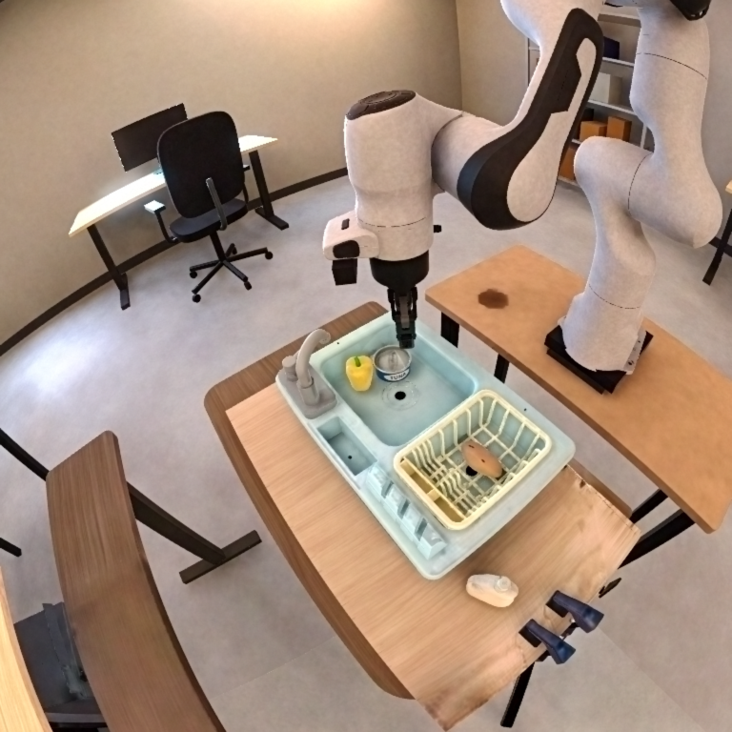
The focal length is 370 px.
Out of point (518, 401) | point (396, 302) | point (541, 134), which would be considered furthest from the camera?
point (518, 401)

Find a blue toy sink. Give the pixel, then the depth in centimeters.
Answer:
[316, 383], 54.6 centimeters

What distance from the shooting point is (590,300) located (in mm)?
543

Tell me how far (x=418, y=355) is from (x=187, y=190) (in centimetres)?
173.1

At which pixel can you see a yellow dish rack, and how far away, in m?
(432, 495), 0.425 m

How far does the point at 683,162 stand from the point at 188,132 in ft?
6.46

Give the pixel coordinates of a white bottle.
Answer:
(486, 583)

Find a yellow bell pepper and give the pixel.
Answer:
(354,369)

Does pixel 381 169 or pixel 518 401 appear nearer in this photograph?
pixel 381 169

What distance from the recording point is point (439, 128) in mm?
318

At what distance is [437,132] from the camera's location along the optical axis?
0.32 meters

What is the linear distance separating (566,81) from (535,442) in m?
0.42

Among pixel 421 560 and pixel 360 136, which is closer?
pixel 360 136

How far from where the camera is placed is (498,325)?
74.4 centimetres

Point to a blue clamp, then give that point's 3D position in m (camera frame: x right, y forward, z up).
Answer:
(584, 620), at (0.258, 0.308, -0.301)

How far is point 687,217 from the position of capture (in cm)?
31.7

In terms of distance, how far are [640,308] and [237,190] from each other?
2.07 meters

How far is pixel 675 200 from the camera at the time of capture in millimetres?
322

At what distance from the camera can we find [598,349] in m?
0.57

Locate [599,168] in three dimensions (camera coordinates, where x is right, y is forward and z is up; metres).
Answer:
(0.338, 0.407, 0.287)

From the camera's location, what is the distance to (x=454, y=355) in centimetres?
56.9

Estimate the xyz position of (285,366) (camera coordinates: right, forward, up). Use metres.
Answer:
(-0.119, 0.535, -0.001)

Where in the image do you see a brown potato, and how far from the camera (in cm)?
[475, 461], 46.2 cm
